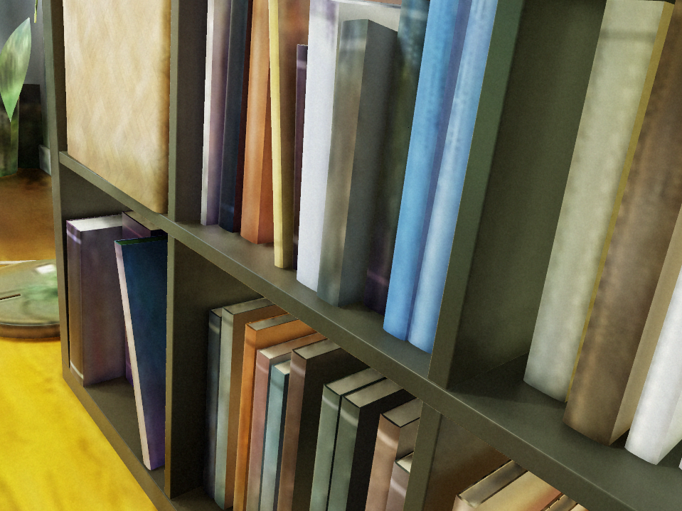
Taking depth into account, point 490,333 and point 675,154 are 0.147 m apart.
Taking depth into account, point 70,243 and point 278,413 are 0.467 m apart.
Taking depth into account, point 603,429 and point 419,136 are 0.200 m apart.
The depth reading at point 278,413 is 0.584 m.
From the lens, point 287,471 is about 0.590 m away.
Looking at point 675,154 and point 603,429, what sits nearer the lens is point 675,154.
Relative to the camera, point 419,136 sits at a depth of 0.374 m.
